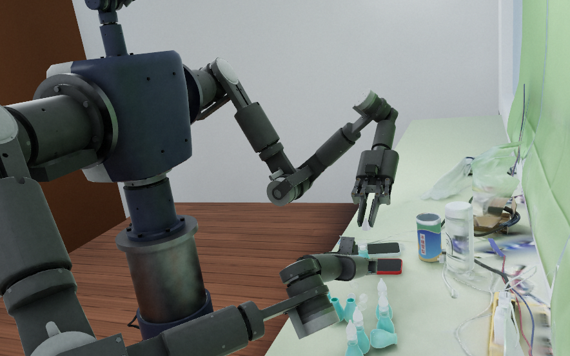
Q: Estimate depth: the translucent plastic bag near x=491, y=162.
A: 53.0 inches.
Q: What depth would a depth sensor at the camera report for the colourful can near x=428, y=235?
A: 48.2 inches.
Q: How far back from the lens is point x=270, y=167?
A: 52.8 inches.
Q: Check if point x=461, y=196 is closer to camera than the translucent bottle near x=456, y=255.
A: No.
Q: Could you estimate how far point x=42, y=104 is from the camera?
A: 30.2 inches.
